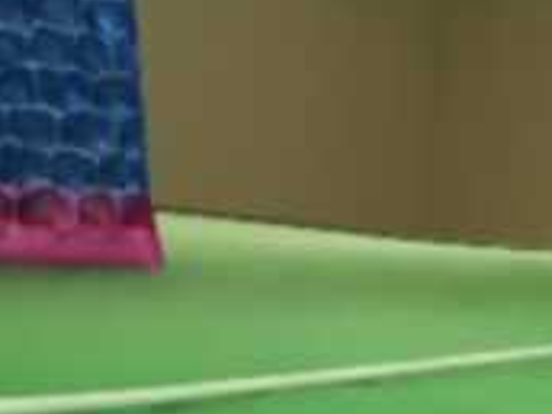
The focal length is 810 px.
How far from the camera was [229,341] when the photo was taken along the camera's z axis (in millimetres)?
163

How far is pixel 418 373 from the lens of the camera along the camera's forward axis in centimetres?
13.9

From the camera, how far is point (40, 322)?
0.175 metres

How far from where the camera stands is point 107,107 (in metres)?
0.281

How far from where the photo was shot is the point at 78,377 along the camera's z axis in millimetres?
129

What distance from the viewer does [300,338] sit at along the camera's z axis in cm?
17.0
